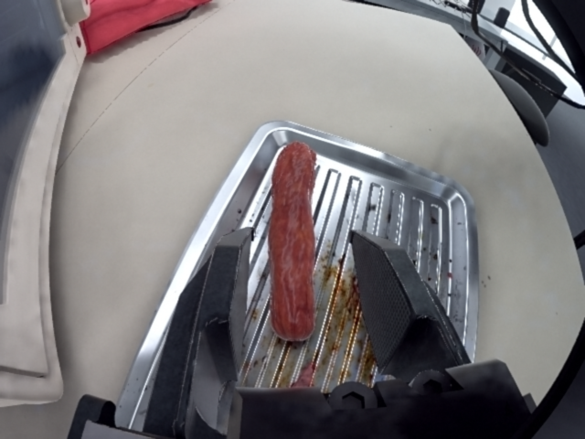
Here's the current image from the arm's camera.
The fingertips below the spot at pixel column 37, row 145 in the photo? yes
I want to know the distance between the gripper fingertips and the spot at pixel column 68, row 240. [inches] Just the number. 4.9
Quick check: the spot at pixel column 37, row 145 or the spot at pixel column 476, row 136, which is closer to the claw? spot at pixel column 37, row 145
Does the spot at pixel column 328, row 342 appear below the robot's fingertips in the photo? yes
